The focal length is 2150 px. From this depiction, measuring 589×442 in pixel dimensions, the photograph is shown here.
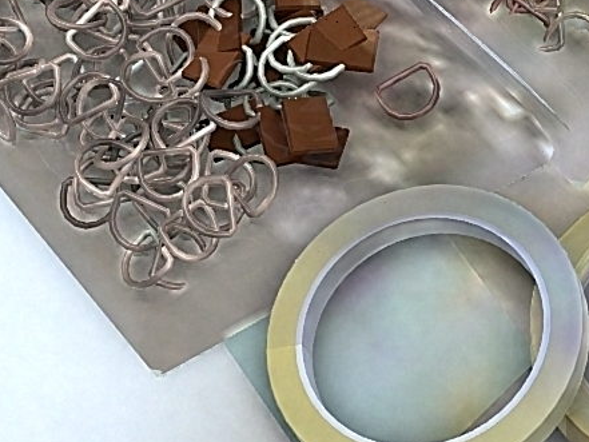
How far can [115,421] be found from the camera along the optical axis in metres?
0.68

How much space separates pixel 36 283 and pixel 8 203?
0.03m

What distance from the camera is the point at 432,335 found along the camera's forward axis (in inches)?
26.65

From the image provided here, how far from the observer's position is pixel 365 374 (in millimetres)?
673

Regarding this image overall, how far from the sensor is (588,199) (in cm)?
69.6

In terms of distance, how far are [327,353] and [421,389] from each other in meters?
0.03

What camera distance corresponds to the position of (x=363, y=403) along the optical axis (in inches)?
26.30

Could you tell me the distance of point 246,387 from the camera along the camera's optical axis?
67.7cm

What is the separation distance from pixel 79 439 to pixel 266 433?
2.33 inches

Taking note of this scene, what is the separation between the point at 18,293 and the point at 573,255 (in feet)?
0.59

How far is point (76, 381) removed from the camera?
68.4 centimetres

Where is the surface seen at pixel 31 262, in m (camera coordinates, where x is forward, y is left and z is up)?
(0.706, 0.087, -0.014)

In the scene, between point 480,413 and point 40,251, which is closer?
point 480,413

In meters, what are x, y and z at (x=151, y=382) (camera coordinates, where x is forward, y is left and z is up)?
(0.681, 0.045, -0.051)

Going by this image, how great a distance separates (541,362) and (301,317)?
0.259 ft

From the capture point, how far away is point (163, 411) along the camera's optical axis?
2.218 ft

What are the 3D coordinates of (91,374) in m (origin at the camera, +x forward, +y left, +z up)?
(0.685, 0.065, -0.049)

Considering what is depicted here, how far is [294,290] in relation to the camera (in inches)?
26.59
